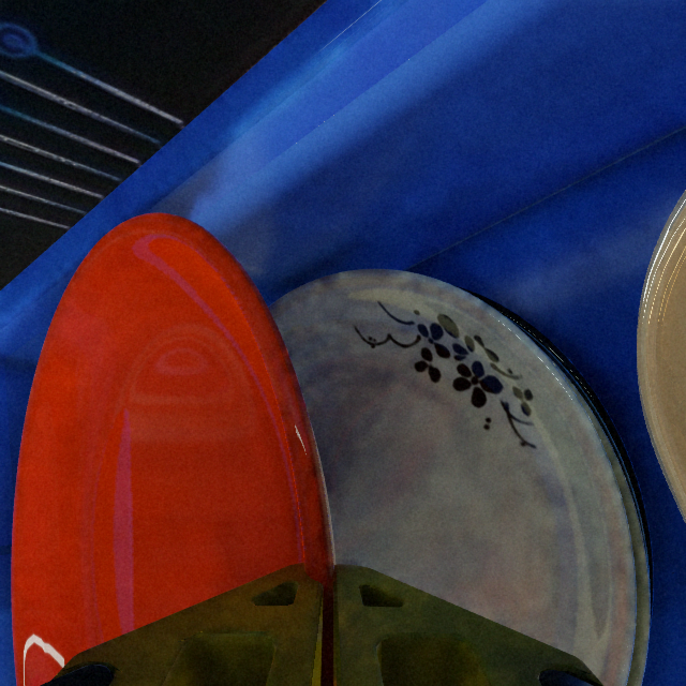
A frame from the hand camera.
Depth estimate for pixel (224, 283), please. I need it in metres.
Somewhere near 0.104 m.
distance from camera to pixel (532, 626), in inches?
5.9 in, roughly.
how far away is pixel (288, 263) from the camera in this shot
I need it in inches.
Roughly 7.3 in.
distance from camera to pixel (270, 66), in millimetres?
The depth is 120 mm.
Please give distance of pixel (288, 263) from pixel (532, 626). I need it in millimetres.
Around 120 mm.
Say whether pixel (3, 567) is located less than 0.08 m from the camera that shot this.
Nope.
